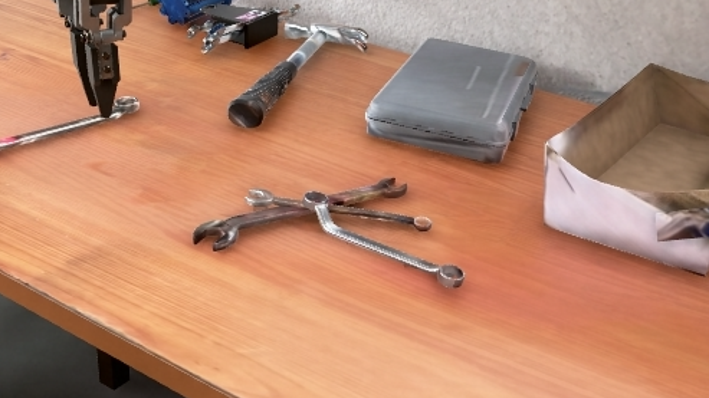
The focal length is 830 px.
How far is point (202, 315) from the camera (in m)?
0.505
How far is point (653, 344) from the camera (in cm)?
51.9
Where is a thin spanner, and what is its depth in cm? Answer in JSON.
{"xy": [387, 216], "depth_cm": 62.0}
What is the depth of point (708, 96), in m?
0.807
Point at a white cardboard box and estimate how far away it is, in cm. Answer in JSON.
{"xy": [636, 193], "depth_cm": 58.7}
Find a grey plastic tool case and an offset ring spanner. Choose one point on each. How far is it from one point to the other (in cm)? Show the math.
Grey plastic tool case: at (483, 121), depth ~ 72.6 cm
Offset ring spanner: at (443, 270), depth ~ 55.0 cm
Offset in the image plane ~ 13.5 cm
Depth offset = 72.6 - 55.0 = 17.6 cm
Total distance = sqrt(offset in the image plane**2 + depth offset**2) = sqrt(13.5**2 + 17.6**2) = 22.2 cm
